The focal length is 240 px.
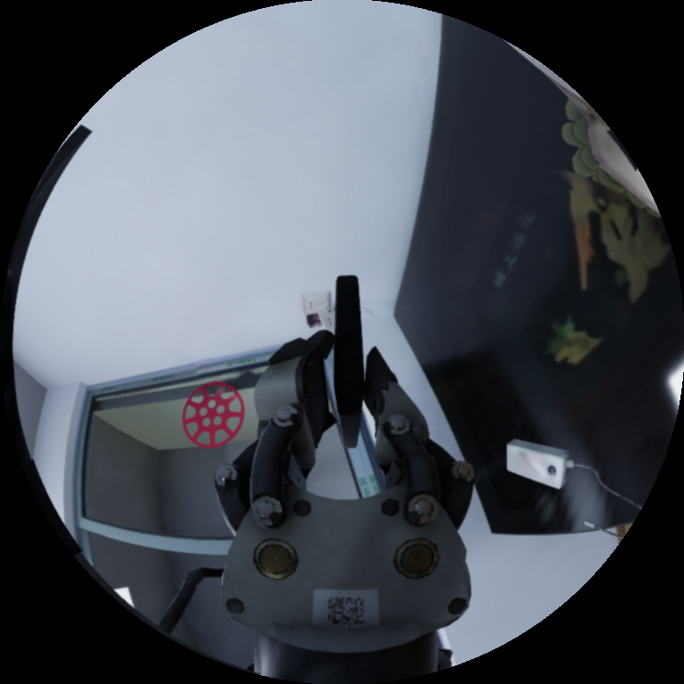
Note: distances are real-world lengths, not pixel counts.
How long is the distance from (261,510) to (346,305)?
0.351ft

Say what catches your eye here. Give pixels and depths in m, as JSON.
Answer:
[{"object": "white power bank", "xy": [526, 462], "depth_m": 0.317}, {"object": "black phone", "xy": [349, 421], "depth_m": 0.145}]

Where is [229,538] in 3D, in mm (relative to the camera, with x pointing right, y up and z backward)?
(-334, -581, -472)

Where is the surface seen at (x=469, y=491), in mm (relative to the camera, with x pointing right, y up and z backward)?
(45, -52, -63)

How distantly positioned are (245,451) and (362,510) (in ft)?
0.173

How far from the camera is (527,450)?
318 mm

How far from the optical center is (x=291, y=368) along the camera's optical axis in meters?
0.086

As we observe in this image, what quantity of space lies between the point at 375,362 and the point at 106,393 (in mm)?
1310

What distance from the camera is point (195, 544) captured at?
43.2 centimetres

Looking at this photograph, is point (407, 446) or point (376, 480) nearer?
point (407, 446)

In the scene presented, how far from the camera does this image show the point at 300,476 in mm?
83

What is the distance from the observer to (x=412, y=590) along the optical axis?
0.116ft

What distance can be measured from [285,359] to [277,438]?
31 mm

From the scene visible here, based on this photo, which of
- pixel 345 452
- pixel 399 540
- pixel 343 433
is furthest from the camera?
pixel 345 452

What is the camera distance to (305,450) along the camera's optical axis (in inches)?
3.49

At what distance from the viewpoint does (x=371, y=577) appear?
40mm

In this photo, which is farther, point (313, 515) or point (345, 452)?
point (345, 452)

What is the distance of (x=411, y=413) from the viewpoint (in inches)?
3.68
